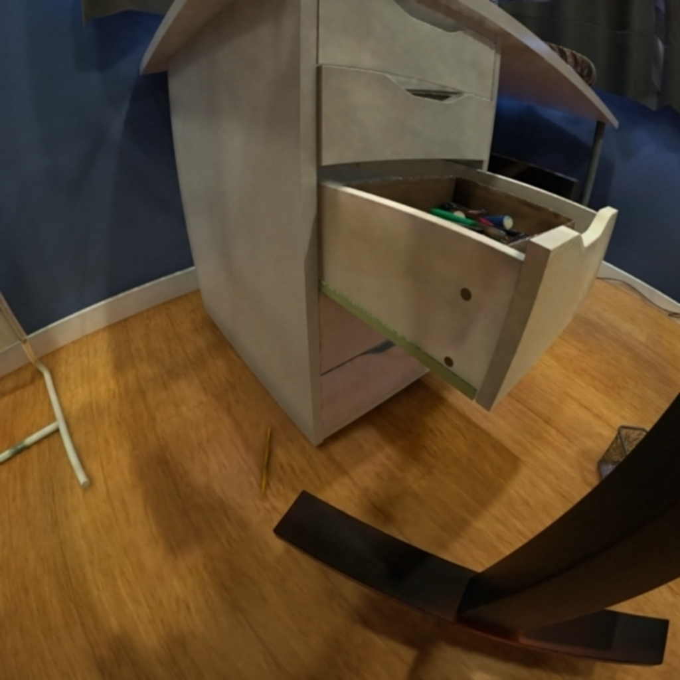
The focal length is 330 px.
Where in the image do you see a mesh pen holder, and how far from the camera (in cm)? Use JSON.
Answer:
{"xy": [601, 467], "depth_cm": 52.4}

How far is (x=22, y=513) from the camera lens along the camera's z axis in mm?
390

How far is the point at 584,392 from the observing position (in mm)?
698

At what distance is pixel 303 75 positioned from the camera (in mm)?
230

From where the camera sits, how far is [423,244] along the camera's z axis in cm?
24.2

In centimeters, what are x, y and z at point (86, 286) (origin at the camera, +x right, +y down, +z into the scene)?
(-75.0, -15.8, 78.3)

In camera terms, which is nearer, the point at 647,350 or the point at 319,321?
the point at 319,321

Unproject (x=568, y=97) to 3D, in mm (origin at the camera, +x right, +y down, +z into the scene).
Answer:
(674, -715, 633)

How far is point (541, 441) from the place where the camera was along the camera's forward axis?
593 millimetres

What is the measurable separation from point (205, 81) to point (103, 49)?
524 millimetres

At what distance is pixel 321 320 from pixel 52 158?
848mm

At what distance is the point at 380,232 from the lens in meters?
0.274

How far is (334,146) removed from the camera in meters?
0.286

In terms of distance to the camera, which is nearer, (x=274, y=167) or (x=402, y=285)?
(x=402, y=285)

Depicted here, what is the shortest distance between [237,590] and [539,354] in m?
0.508

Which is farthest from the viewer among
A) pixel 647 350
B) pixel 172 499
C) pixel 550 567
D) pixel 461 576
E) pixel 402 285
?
pixel 647 350

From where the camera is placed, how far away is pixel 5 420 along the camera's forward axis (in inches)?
21.80

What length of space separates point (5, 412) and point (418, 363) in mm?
1092
